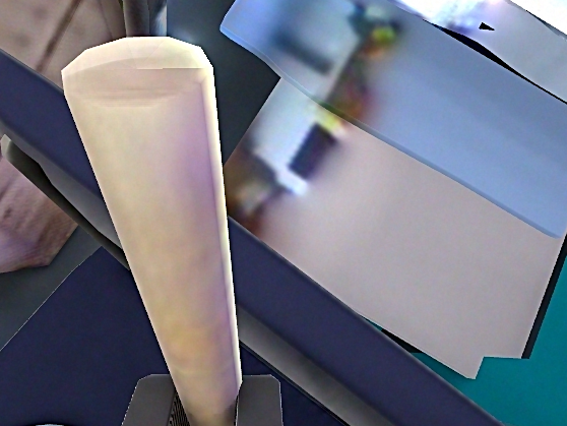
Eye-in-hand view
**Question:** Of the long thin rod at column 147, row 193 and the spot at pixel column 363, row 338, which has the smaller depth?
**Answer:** the long thin rod at column 147, row 193

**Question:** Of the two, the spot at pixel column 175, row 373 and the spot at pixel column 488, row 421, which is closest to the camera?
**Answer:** the spot at pixel column 175, row 373

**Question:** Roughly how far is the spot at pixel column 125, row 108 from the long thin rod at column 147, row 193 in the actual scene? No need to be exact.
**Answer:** 1 centimeter

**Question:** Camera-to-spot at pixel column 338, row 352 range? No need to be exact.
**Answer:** 15 centimeters

